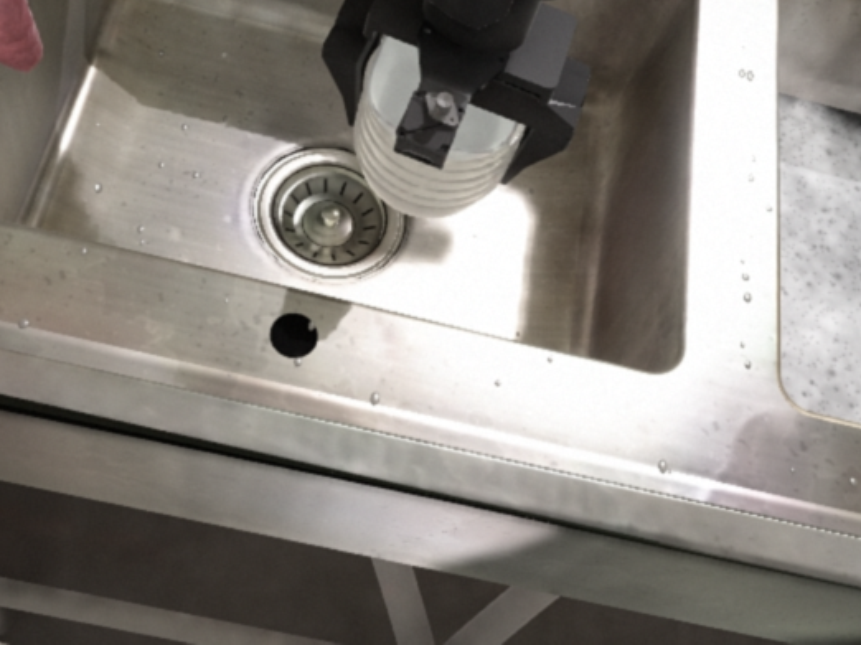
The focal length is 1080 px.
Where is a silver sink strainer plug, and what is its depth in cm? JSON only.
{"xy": [345, 228], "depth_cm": 79.9}
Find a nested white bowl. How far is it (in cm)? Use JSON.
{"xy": [383, 182], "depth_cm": 60.7}
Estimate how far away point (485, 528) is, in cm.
41.1
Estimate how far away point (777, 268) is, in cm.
61.1
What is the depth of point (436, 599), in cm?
121.9
